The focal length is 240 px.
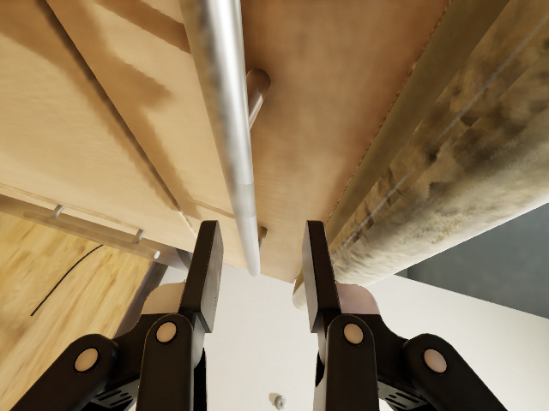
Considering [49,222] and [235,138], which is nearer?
[235,138]

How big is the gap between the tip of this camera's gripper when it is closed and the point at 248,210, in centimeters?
1.3

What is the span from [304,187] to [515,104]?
3.53 inches

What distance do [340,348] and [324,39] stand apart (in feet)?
0.267

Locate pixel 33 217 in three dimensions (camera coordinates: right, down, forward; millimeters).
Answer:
(-324, 15, 316)

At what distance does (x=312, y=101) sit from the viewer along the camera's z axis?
8.3 centimetres

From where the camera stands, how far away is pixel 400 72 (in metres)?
0.068

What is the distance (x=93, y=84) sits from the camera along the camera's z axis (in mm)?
106

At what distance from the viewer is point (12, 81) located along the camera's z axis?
119mm

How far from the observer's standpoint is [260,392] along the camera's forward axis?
1.225m

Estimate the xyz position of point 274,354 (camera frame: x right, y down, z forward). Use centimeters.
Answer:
(-0.6, 79.7, 130.7)

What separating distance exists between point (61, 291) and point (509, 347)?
2.208 meters

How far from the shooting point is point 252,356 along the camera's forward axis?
129.6 cm

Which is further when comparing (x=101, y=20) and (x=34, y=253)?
(x=34, y=253)

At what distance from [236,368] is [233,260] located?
123.8 cm

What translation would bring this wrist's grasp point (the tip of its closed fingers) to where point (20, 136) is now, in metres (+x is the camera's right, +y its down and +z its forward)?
(-0.181, -0.063, 0.065)

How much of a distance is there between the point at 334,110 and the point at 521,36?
0.161ft

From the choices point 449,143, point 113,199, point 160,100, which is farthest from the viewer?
point 113,199

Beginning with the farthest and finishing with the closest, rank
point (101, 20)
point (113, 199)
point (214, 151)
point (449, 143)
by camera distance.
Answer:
point (113, 199), point (214, 151), point (101, 20), point (449, 143)

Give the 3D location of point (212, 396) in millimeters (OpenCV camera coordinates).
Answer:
(-314, 957, 1207)

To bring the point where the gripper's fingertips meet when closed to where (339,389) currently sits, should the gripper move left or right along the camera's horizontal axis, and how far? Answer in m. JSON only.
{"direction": "right", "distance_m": 0.020}

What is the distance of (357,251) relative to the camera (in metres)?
0.114

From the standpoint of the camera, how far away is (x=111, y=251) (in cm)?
112.3

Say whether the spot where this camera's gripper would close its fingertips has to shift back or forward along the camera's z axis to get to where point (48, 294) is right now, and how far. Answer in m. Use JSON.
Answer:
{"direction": "forward", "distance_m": 0.745}

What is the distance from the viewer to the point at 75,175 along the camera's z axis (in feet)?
0.687

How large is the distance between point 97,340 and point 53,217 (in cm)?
36.3
